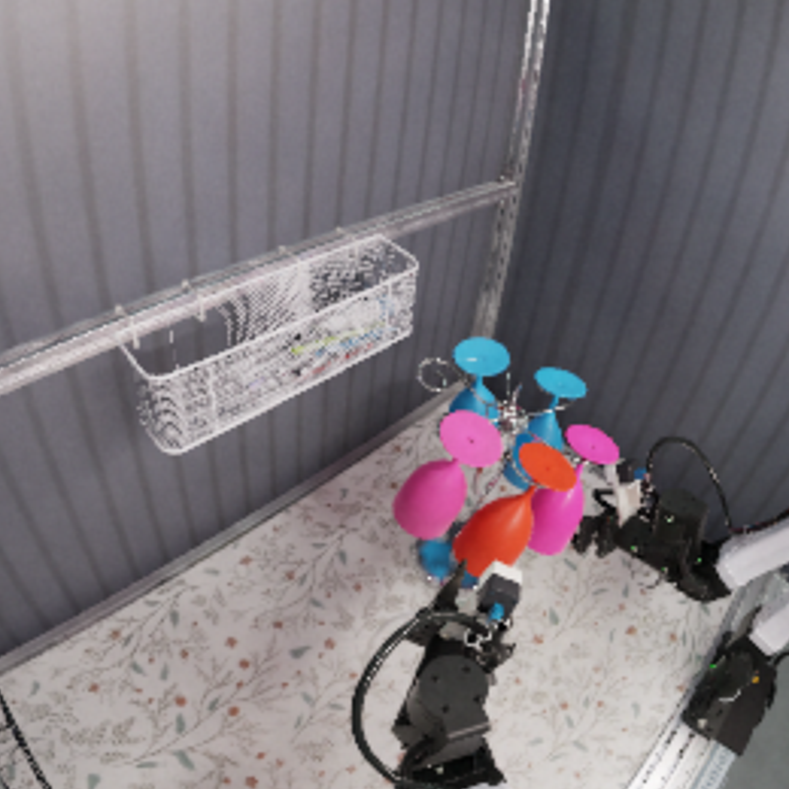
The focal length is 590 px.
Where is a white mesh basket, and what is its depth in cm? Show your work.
Pixel: (265, 402)
Edges: (255, 279), (299, 394)
Size in the image = sqrt((299 - 255)**2 + (394 - 279)**2) = 123 px
Physical size ~ 14.4 cm
Distance from the camera = focal length * physical size / size in the image = 590 * 14.4 / 123 = 69.1 cm
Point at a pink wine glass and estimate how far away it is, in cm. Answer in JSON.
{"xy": [438, 496], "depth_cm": 66.9}
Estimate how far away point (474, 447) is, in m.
0.62
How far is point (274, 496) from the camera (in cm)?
102.3
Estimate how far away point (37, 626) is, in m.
0.77
